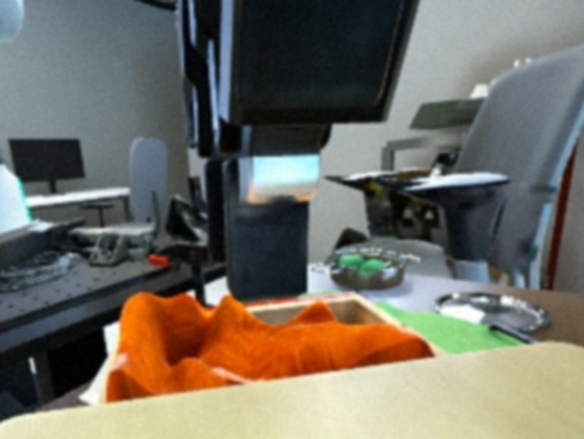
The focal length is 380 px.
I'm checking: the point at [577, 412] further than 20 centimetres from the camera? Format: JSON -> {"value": false}
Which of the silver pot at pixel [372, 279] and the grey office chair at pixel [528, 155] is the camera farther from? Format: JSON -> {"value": "grey office chair"}
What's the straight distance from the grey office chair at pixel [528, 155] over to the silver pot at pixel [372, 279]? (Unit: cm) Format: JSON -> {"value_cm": 86.7}
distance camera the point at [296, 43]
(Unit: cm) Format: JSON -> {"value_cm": 6.7}
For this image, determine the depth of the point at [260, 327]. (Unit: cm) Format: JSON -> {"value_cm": 13.9}
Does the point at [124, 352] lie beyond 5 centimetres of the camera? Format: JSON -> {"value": true}
